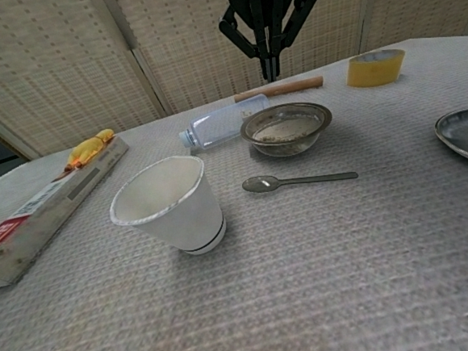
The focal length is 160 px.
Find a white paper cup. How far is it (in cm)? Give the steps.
Location: (199, 223)
Opposite edges: (129, 180), (224, 217)
Size in the image = √((224 - 129)² + (217 - 180)²) = 102 px
Actual size ≈ 9.2 cm
Depth = focal length × actual size / size in the image = 160 × 9.2 / 102 = 14.4 cm
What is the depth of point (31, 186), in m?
0.40
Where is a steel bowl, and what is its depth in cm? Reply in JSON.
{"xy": [256, 126], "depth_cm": 29.6}
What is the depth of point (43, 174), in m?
0.44
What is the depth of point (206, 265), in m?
0.15
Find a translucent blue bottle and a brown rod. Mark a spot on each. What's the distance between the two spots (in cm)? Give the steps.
Translucent blue bottle: pixel (231, 117), depth ≈ 29.5 cm
Brown rod: pixel (269, 93), depth ≈ 45.2 cm
Difference in the image plane ≈ 14.8 cm
Depth difference = 45.2 - 29.5 = 15.7 cm
Distance = √(difference in the image plane² + depth difference²) = √(14.8² + 15.7²) = 21.6 cm
